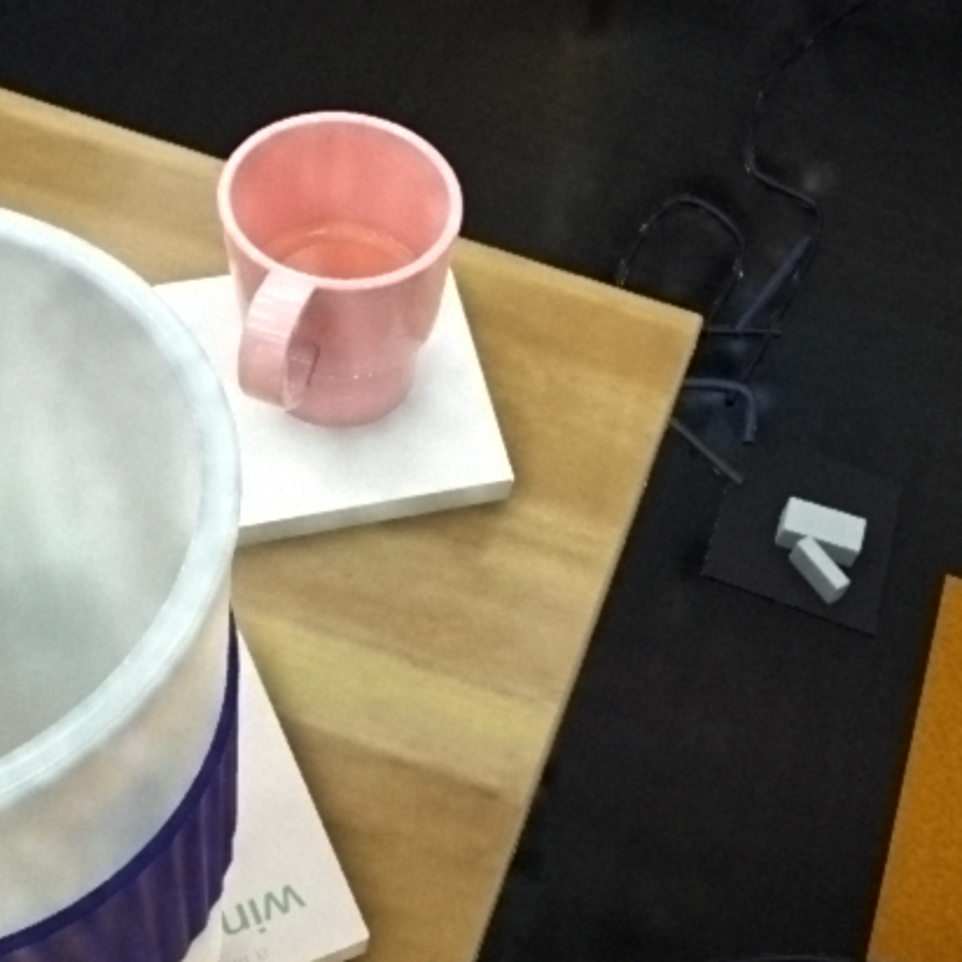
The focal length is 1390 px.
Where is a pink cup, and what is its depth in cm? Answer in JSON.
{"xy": [304, 267], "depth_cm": 38.5}
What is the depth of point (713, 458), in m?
1.321
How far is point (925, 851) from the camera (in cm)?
115.6
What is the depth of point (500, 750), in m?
0.368
